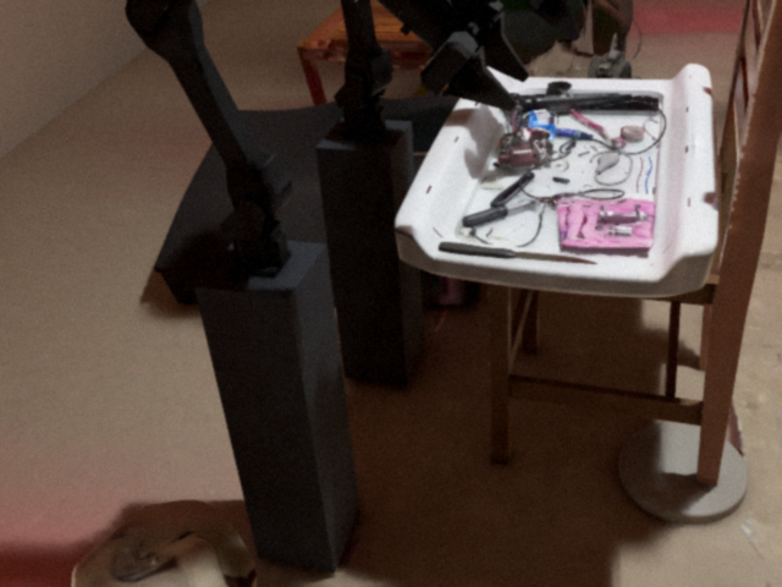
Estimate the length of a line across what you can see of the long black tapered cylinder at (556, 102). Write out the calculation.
Physical size ≈ 18.4 cm
Edge pixels: (520, 104), (619, 100)
Apparent size = sqrt((619 - 520)^2 + (104 - 100)^2) = 99 px
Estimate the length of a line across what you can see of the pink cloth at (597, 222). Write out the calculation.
Physical size ≈ 13.0 cm
Edge pixels: (558, 222), (654, 222)
Apparent size = 654 - 558 = 96 px
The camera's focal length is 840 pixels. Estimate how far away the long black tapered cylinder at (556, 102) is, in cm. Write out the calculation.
Depth = focal length * physical size / apparent size = 840 * 18.4 / 99 = 156.1 cm
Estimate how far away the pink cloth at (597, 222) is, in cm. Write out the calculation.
Depth = focal length * physical size / apparent size = 840 * 13.0 / 96 = 113.8 cm
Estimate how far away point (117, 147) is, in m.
2.833
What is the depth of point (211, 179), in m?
2.182
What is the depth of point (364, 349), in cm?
173.2
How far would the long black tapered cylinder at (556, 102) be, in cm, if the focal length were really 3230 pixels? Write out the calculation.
Depth = focal length * physical size / apparent size = 3230 * 18.4 / 99 = 600.3 cm
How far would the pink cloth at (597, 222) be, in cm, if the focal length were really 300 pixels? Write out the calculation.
Depth = focal length * physical size / apparent size = 300 * 13.0 / 96 = 40.6 cm
